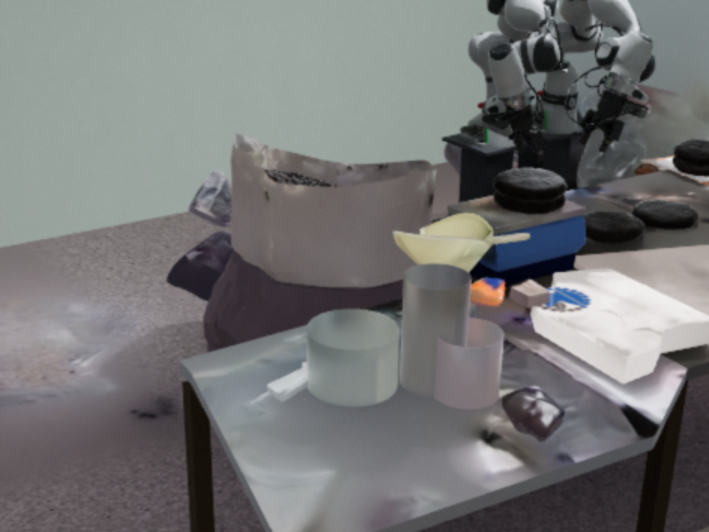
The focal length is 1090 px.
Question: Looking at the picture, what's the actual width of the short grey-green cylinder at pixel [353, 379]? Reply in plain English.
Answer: About 0.22 metres, judging by the image.

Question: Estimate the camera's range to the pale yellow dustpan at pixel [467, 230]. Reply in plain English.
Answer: I'd say 2.91 metres.

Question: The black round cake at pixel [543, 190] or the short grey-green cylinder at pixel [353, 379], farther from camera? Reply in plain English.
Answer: I'd go with the black round cake.

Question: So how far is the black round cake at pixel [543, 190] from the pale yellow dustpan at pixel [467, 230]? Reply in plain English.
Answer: I get 0.36 metres.

